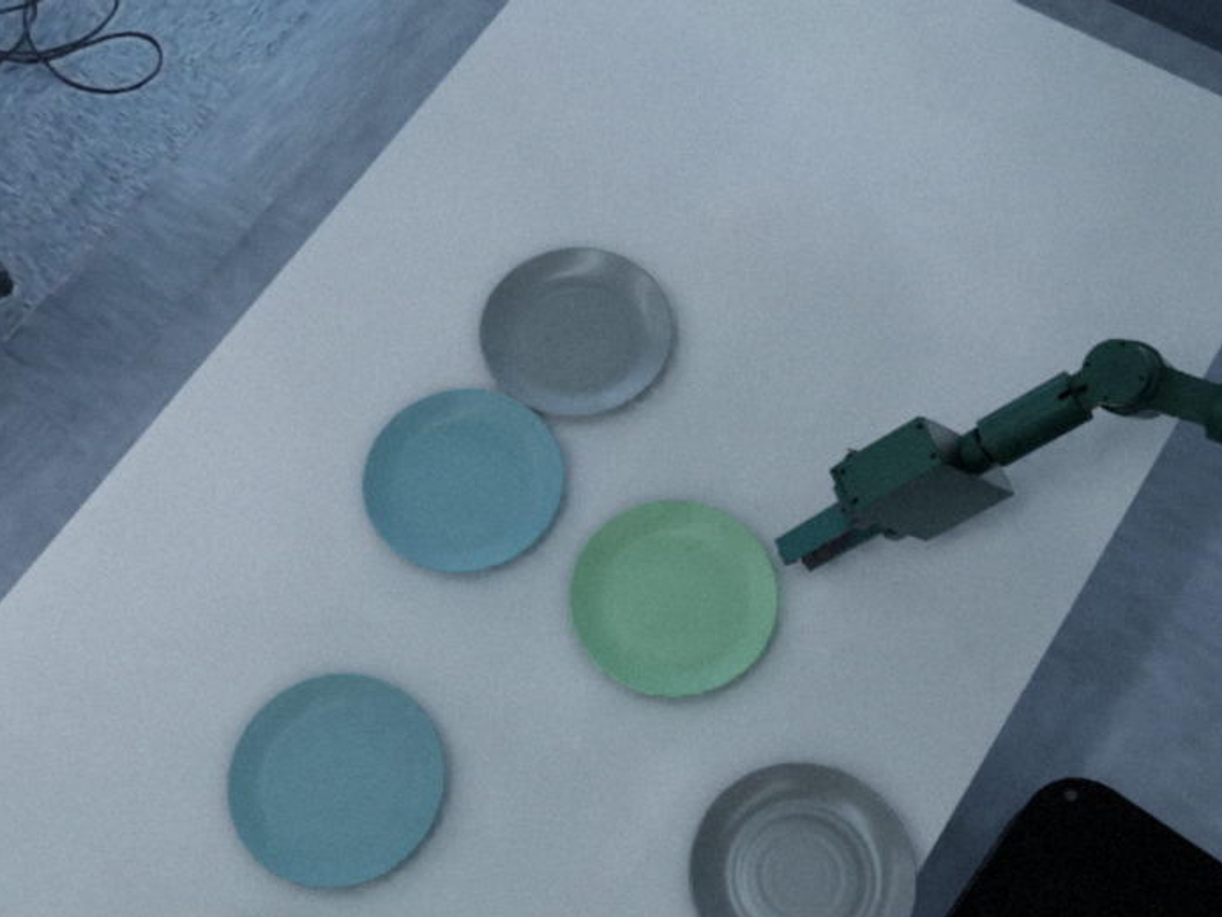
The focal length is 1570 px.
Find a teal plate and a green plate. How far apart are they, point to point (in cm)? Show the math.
Teal plate: pixel (359, 769), depth ≈ 133.1 cm
Green plate: pixel (719, 592), depth ≈ 138.1 cm
Difference in the image plane ≈ 34.2 cm
Depth difference = 138.1 − 133.1 = 5.0 cm
Straight-line distance = √(difference in the image plane² + depth difference²) = √(34.2² + 5.0²) = 34.6 cm
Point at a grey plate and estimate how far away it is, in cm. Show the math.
Pixel: (806, 896)
Edge pixels: (689, 876), (916, 876)
Size in the image = 916 − 689 = 227 px
Physical size ≈ 18.2 cm
Depth = focal length × physical size / size in the image = 1570 × 18.2 / 227 = 125.9 cm
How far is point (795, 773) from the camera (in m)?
1.305
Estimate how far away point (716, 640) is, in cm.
136.4
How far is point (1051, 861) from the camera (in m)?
1.656
